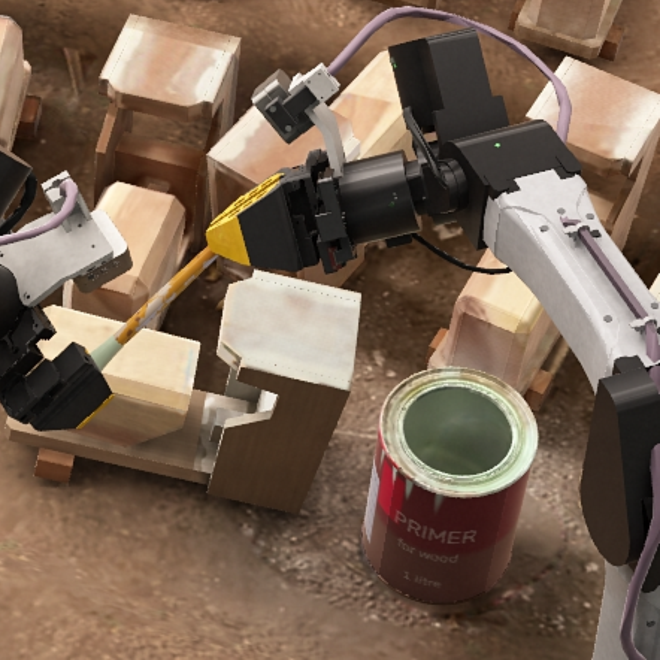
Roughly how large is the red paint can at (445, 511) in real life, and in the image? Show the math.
True span ≈ 18.8 cm
Endpoints: (431, 604), (468, 368)
Apparent span = √((468 − 431)² + (604 − 368)²) = 239 px
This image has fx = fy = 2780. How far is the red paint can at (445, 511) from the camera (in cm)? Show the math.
Depth = focal length × true span / apparent span = 2780 × 18.8 / 239 = 218.7 cm
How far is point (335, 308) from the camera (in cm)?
211.3
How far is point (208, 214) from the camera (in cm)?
233.1
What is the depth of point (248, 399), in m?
2.232
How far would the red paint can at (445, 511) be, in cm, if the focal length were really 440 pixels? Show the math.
Depth = focal length × true span / apparent span = 440 × 18.8 / 239 = 34.6 cm
